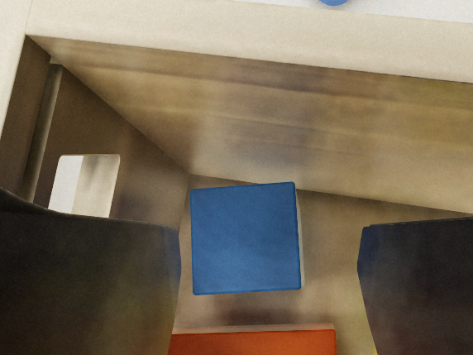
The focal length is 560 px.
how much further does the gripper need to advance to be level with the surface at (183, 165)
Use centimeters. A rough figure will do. 8
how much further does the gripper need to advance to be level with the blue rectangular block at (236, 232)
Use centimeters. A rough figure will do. 3
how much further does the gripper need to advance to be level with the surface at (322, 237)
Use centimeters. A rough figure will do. 7
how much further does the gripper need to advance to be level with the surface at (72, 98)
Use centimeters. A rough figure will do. 2
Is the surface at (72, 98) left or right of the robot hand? left
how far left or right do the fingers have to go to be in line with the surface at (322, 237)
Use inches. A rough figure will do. right: 1
